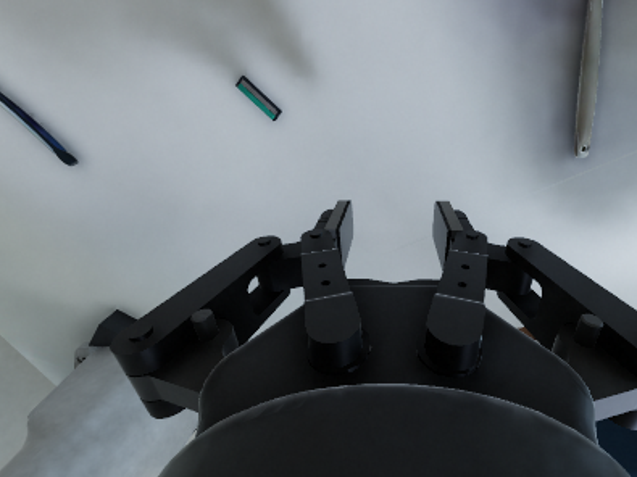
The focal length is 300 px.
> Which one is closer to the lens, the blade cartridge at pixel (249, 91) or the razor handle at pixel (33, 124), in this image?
the blade cartridge
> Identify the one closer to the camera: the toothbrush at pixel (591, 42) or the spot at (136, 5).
the toothbrush at pixel (591, 42)
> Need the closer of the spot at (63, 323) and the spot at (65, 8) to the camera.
the spot at (65, 8)
